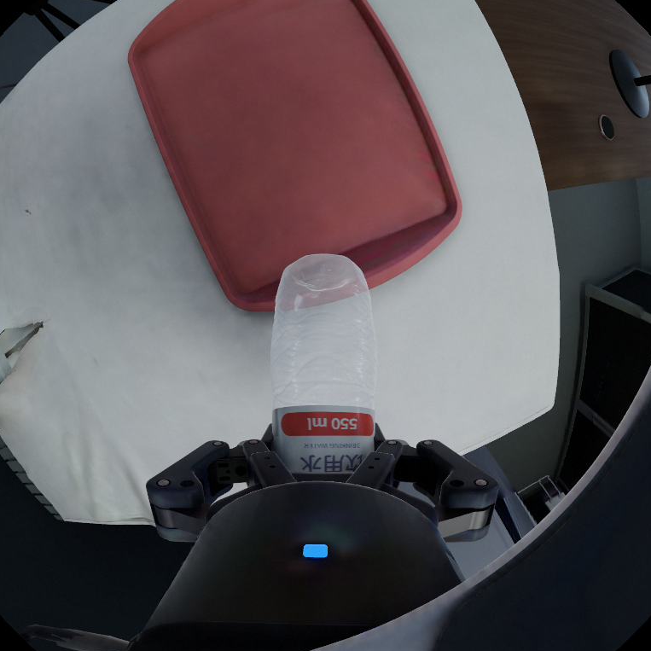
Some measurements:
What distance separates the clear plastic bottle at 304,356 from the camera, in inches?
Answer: about 6.6 in
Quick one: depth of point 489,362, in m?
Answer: about 0.359 m
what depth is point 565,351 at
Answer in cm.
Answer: about 128.5 cm
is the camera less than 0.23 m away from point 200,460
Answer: yes
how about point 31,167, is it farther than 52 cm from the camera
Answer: no
